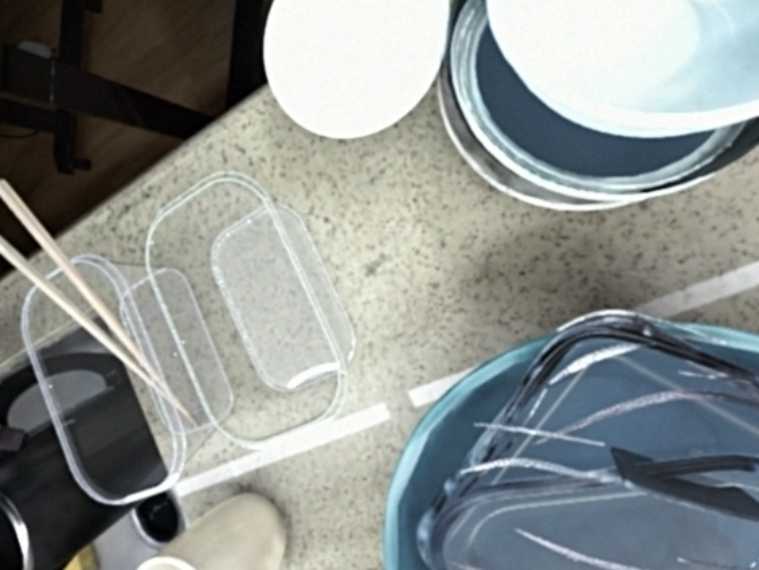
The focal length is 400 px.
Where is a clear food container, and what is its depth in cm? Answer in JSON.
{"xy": [269, 317], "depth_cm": 35.6}
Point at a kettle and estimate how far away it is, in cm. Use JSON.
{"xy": [26, 507], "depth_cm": 38.4}
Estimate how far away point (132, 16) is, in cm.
148.5
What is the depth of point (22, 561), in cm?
44.2
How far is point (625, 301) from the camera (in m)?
0.271
